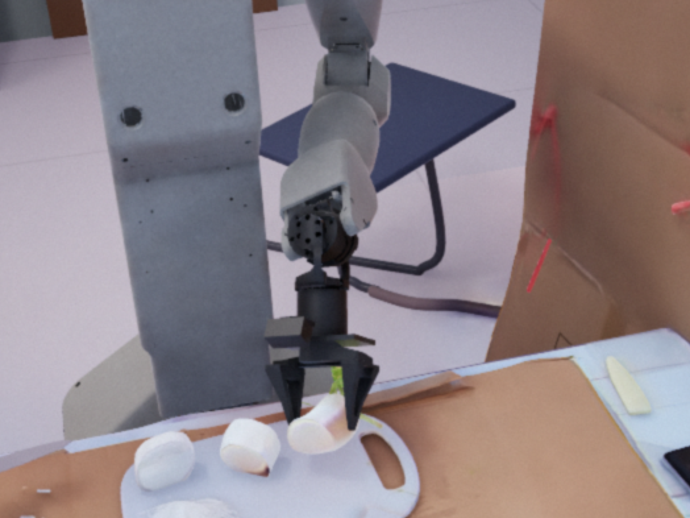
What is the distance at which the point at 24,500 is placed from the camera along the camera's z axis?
4.293 feet

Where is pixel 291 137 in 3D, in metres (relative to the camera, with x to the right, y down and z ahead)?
(-0.119, -0.270, 2.633)

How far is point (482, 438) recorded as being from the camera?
1.360m

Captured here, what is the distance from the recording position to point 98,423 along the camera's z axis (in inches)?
76.24

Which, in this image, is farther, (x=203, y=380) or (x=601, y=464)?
(x=203, y=380)

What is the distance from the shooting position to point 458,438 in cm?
136.2

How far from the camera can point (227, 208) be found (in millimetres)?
1523

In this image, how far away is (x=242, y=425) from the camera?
130.9cm

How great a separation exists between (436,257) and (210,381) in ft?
4.376

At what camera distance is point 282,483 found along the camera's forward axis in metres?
1.304

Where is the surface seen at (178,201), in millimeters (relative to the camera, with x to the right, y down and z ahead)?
(-211, -74, 1501)

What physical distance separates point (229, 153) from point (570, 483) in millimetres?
567

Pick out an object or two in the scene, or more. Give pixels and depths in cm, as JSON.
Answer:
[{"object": "long brown strip", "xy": [379, 397], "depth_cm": 141.5}, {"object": "thick white radish chunk", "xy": [167, 465], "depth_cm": 129.6}, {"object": "pale tapered slab", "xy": [623, 389], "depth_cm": 141.7}]

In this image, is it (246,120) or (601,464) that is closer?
(601,464)

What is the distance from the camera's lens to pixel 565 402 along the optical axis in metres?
1.403

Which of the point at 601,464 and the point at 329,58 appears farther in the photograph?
the point at 329,58

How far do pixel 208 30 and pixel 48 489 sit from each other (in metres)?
0.544

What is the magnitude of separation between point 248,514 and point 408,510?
6.78 inches
